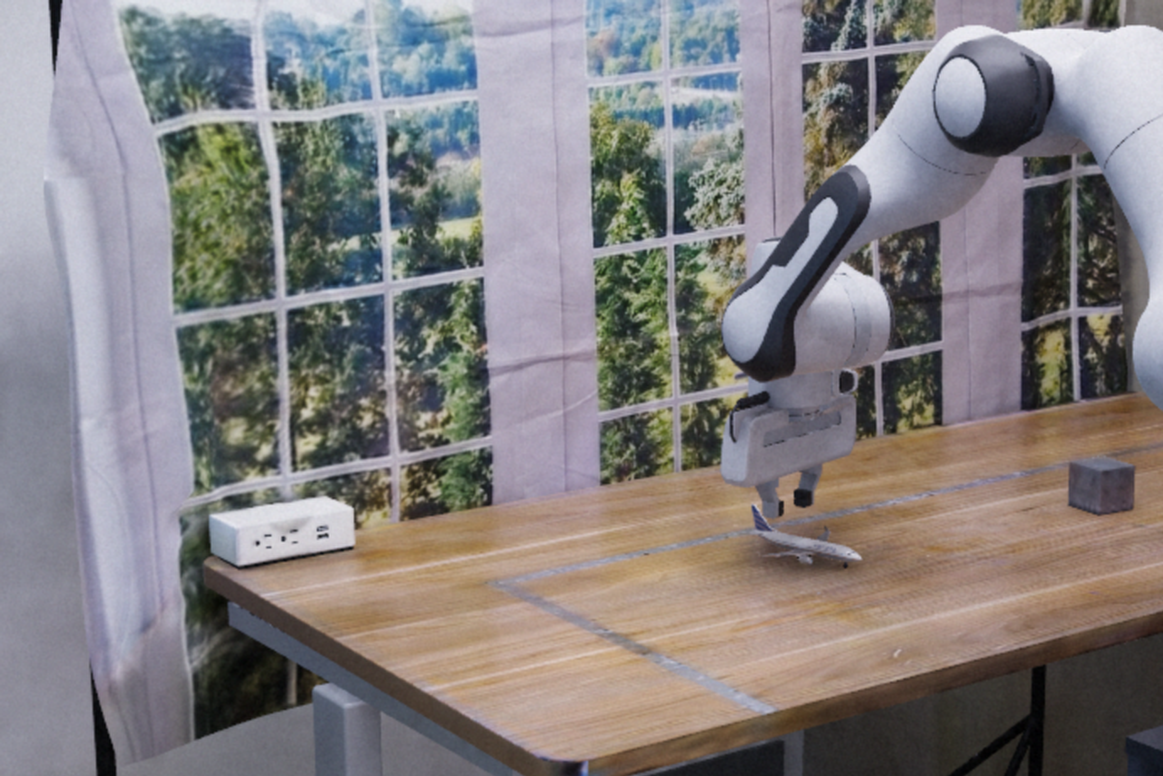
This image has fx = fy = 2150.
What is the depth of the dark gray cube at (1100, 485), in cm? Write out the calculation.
True size ≈ 7.5 cm
Edges: (1068, 485), (1134, 485)
Size in pixels = 1134 - 1068 = 66 px
Depth = focal length · true size / size in pixels = 2150 · 7.5 / 66 = 244.3 cm
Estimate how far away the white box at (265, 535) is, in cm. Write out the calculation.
True size ≈ 15.4 cm
Edges: (211, 544), (353, 521)
Size in pixels = √((353 - 211)² + (544 - 521)²) = 144 px
Depth = focal length · true size / size in pixels = 2150 · 15.4 / 144 = 229.9 cm
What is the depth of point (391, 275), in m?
2.387
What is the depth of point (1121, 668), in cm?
325.5
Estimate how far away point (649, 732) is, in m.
1.806
